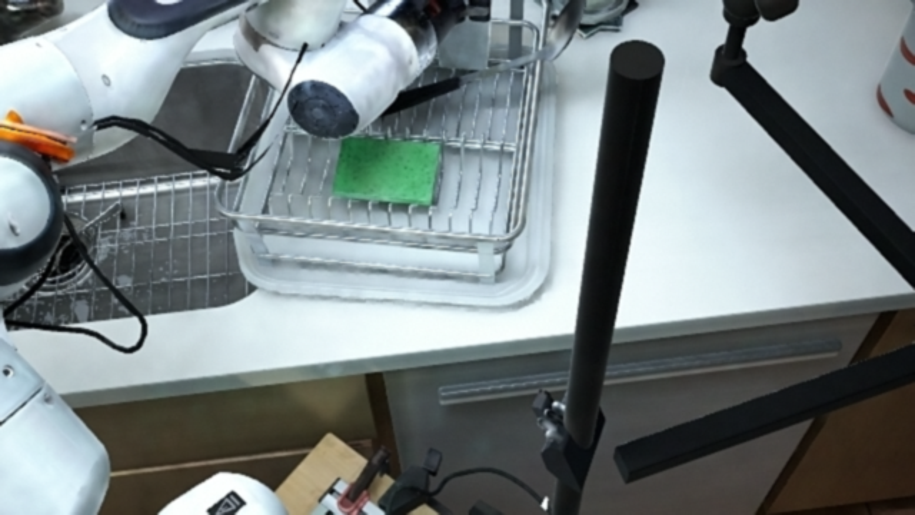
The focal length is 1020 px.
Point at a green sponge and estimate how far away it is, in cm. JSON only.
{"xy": [366, 169], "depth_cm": 120.4}
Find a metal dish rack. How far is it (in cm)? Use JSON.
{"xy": [483, 255], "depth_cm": 110.6}
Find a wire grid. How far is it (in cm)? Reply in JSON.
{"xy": [66, 188], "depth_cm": 156.0}
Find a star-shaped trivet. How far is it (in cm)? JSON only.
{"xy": [615, 25], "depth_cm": 139.8}
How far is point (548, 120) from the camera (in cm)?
128.6
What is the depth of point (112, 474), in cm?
134.4
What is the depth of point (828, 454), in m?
1.618
